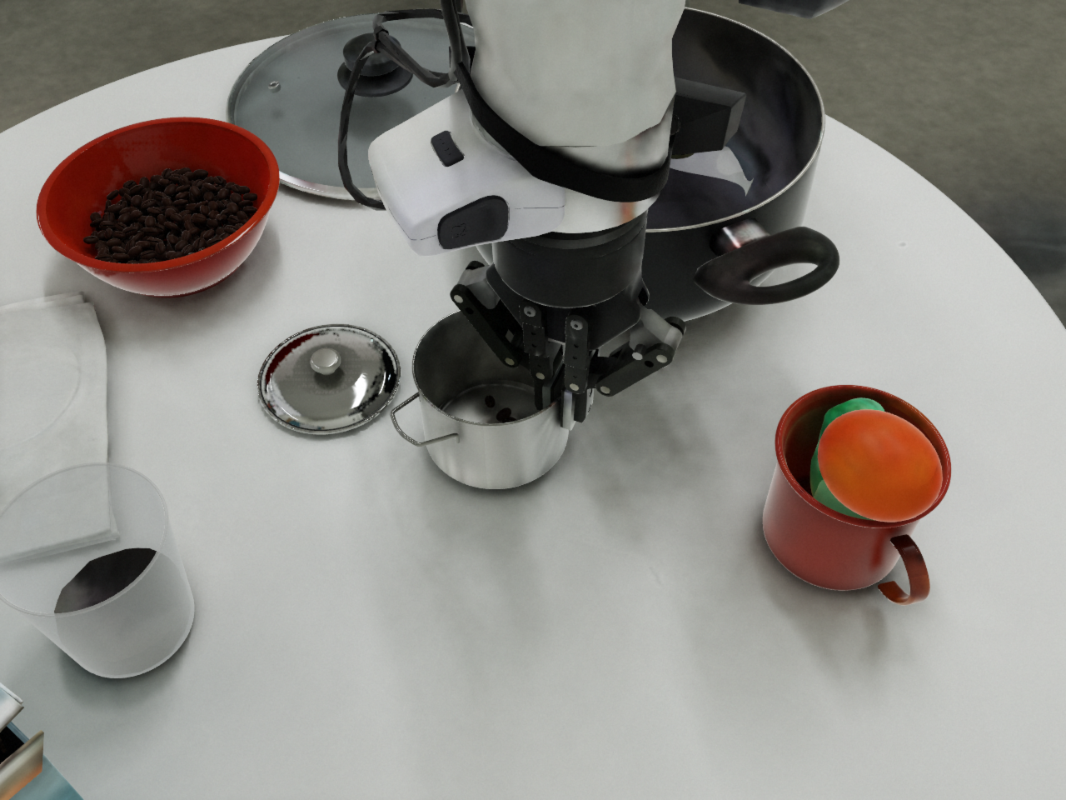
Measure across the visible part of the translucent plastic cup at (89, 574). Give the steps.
Physical span ≈ 11.4 cm
Opposite edges: (60, 469), (119, 678)
Span in the image = √((119 - 60)² + (678 - 469)²) = 217 px
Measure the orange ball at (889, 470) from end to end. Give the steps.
Physical span ≈ 6.1 cm
Opposite edges: (821, 436), (938, 495)
Span in the image = √((938 - 821)² + (495 - 436)²) = 131 px
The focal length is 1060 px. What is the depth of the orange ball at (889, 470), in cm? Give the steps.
Distance = focal length · physical span / span in the image = 1060 · 6.1 / 131 = 49.4 cm
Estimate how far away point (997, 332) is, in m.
0.72
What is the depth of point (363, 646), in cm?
57.4
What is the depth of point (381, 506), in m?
0.63
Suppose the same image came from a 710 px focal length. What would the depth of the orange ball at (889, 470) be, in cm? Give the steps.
Distance = focal length · physical span / span in the image = 710 · 6.1 / 131 = 33.1 cm
